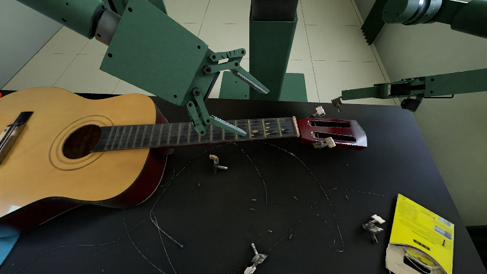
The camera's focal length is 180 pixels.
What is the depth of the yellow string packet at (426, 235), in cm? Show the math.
Real size ≈ 12.0 cm
Opposite edges: (391, 233), (453, 237)
Apparent size = √((453 - 391)² + (237 - 233)²) = 62 px
Depth = focal length · real size / apparent size = 180 · 12.0 / 62 = 34.8 cm
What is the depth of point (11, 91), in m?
0.596
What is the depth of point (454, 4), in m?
0.430
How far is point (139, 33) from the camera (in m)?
0.204
